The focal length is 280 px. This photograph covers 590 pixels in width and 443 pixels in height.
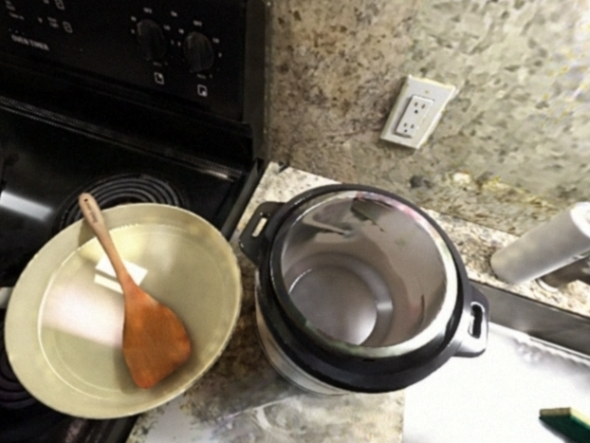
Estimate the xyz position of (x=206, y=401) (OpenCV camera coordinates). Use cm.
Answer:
(-13.2, 26.8, 39.0)

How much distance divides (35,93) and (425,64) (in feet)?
2.59

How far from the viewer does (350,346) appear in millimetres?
257

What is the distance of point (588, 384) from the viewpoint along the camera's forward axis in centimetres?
60.0

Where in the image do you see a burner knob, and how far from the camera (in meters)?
(153, 48), 0.400 meters

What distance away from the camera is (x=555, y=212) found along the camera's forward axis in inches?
21.86

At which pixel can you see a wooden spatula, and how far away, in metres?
[153,339], 0.359 metres

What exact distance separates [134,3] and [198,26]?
3.68 inches

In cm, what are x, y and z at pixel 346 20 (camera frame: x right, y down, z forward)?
(7.1, -28.2, 41.4)

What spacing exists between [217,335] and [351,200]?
26.5 cm

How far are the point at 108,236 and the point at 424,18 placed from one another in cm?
52.4

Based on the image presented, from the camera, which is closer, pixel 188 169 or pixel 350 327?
pixel 350 327

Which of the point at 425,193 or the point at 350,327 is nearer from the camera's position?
the point at 350,327

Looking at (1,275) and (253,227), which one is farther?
(1,275)

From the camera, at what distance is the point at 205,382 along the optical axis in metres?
0.40

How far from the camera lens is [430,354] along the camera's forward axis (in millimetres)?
288

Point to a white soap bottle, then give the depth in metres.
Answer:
[521, 255], 0.510 metres

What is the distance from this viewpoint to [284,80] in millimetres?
509

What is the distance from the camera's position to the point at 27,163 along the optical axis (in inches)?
20.79

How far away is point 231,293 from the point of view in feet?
1.35

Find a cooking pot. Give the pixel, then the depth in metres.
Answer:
(346,270), 0.490 metres
